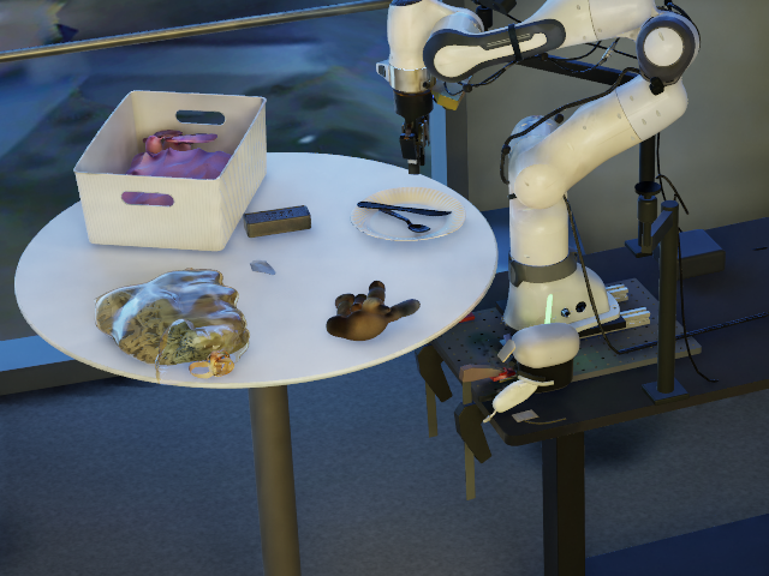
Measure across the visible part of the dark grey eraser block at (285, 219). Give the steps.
Actual span ≈ 13.1 cm
Edges: (244, 226), (311, 216)
Span in pixels = sqrt((311 - 244)^2 + (226 - 216)^2) = 68 px
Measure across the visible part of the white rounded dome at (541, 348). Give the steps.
Actual span ≈ 13.4 cm
Edges: (522, 330), (572, 378)
Span in pixels = sqrt((572 - 522)^2 + (378 - 330)^2) = 69 px
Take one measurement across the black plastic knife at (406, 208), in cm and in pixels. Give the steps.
Actual span ≈ 18.4 cm
Edges: (357, 203), (448, 214)
Span in pixels = sqrt((448 - 357)^2 + (214 - 203)^2) = 92 px
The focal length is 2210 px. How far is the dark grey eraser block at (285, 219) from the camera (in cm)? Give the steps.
Distance = focal length * actual span / span in pixels = 2210 * 13.1 / 68 = 425.8 cm
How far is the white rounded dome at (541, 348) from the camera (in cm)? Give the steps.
Distance = focal length * actual span / span in pixels = 2210 * 13.4 / 69 = 429.2 cm
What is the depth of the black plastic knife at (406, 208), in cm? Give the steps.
Distance = focal length * actual span / span in pixels = 2210 * 18.4 / 92 = 442.0 cm
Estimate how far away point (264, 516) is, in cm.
446.5
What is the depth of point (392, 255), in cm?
419.2
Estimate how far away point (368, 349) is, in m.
3.890
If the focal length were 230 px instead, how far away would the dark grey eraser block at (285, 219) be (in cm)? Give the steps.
Distance = focal length * actual span / span in pixels = 230 * 13.1 / 68 = 44.3 cm
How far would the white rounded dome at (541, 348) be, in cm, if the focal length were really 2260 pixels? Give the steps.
Distance = focal length * actual span / span in pixels = 2260 * 13.4 / 69 = 438.9 cm
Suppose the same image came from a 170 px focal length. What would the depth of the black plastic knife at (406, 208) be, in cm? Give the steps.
Distance = focal length * actual span / span in pixels = 170 * 18.4 / 92 = 34.0 cm
